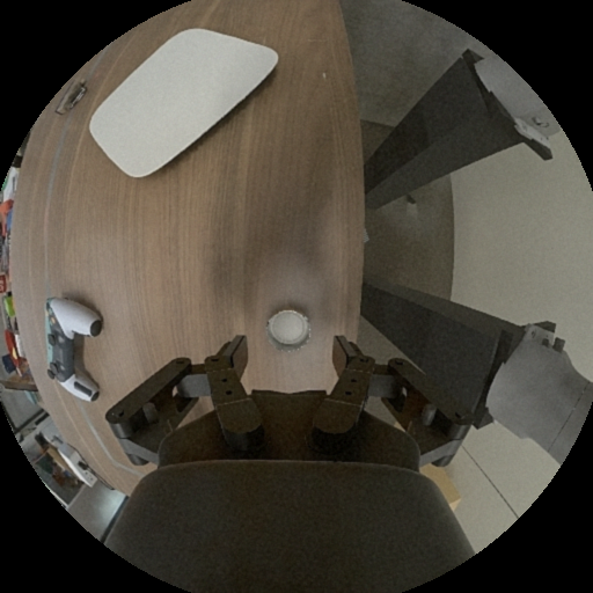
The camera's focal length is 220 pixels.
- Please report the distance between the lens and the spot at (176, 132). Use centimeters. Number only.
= 15
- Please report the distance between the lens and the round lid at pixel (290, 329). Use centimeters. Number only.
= 20
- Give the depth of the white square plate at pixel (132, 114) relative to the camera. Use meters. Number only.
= 0.14
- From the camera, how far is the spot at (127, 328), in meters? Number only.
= 0.20
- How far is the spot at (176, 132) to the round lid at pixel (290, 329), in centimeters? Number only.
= 23
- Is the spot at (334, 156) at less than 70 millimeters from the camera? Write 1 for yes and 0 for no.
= 0
